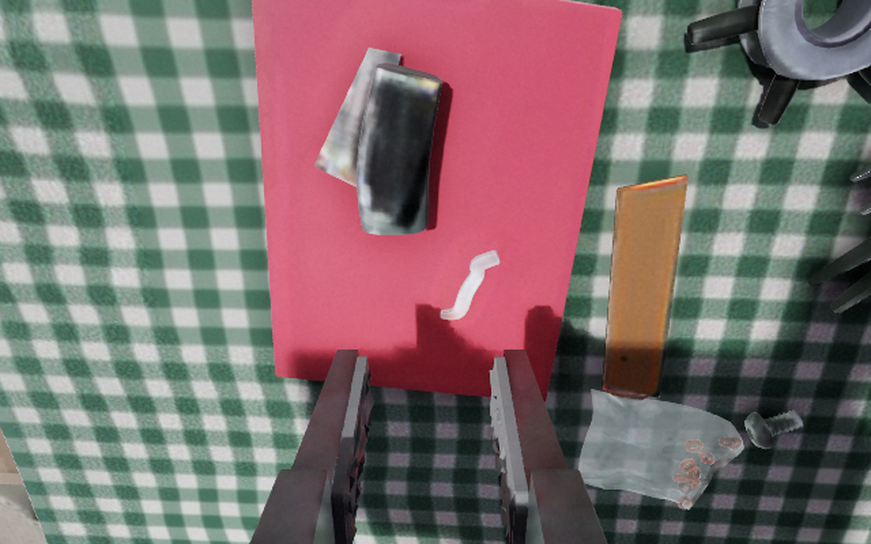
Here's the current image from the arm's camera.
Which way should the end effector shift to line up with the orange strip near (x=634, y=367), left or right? I'm going with right.
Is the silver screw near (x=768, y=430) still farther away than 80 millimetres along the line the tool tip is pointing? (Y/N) N.
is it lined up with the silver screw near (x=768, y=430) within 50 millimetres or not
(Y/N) N.
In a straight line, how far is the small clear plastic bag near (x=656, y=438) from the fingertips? Looks like 113 millimetres.
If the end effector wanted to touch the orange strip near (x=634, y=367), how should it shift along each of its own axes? It's 65 millimetres right, 38 millimetres down and 60 millimetres forward in the gripper's frame.
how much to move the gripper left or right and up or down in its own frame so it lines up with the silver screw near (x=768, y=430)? The in-plane displacement from the gripper axis to the silver screw near (x=768, y=430) amounts to 107 millimetres right and 55 millimetres down.
